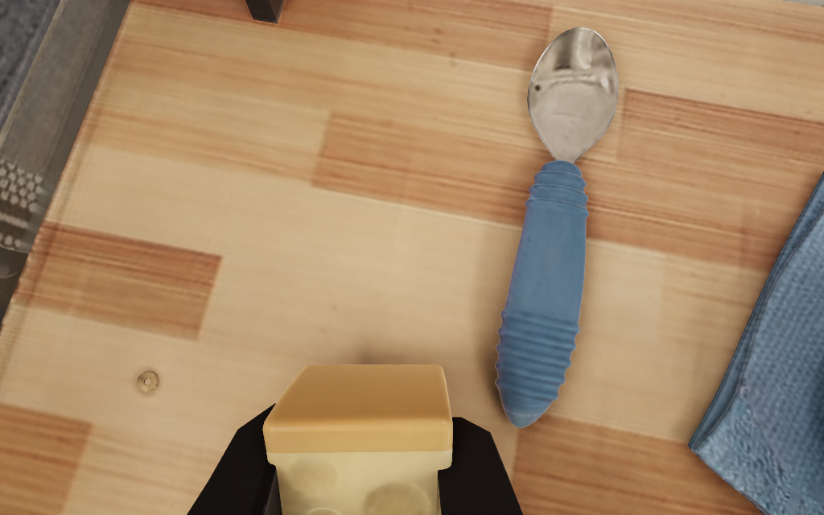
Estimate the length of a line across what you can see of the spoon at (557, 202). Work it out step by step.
True size ≈ 13.6 cm
Edges: (525, 427), (582, 27)
Size in the image = √((582 − 525)² + (427 − 27)²) = 404 px
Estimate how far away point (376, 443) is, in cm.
9.1
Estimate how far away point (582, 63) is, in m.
0.167
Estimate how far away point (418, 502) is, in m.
0.100
